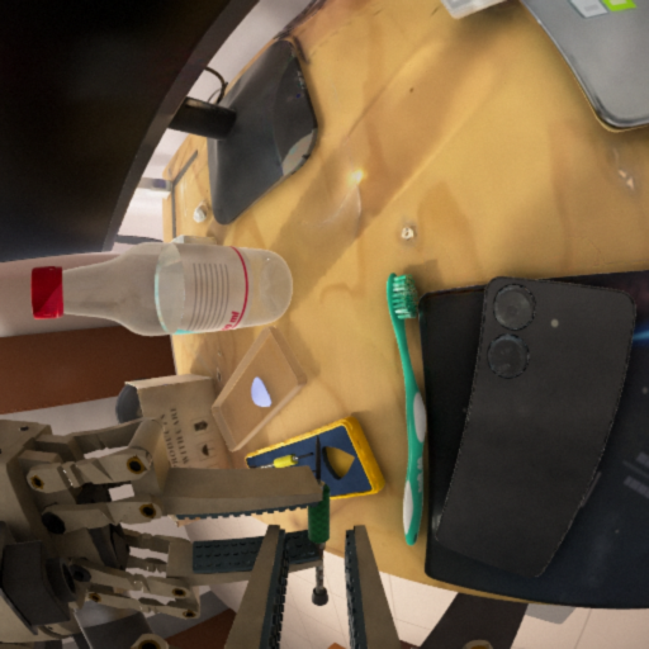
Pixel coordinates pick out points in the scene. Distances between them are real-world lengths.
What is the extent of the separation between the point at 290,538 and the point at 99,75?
292 millimetres

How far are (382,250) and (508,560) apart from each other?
21.7 centimetres

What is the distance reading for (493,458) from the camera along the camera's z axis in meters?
0.147

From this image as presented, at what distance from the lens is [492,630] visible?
255mm

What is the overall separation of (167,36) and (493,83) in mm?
199

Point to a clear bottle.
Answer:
(170, 276)

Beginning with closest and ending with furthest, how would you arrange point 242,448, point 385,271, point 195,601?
point 195,601, point 385,271, point 242,448

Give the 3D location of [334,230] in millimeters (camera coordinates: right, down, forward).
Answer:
(7, -69, 228)

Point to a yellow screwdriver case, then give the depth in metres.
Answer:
(361,453), 0.214 metres

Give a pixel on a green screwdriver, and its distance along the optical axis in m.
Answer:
(316, 530), 0.118 m

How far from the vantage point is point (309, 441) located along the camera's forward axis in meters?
0.247

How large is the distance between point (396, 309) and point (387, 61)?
0.186m

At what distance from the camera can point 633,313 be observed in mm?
96

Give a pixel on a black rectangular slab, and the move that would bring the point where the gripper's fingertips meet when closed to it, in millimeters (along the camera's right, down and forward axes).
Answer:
(546, 453), offset (115, -19, 26)

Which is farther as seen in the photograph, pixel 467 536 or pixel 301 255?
pixel 301 255

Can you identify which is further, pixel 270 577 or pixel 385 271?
pixel 385 271

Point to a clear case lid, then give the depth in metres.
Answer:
(228, 406), 0.353 metres

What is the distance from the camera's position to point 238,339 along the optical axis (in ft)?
1.074

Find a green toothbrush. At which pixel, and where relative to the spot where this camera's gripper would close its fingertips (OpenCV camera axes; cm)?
[413, 502], offset (6.1, 3.3, 8.3)

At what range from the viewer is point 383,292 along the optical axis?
204mm

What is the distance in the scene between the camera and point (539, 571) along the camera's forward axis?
4.74 inches

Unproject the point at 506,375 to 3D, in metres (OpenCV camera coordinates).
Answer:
(0.091, 0.026, 0.141)

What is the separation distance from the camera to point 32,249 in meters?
0.284
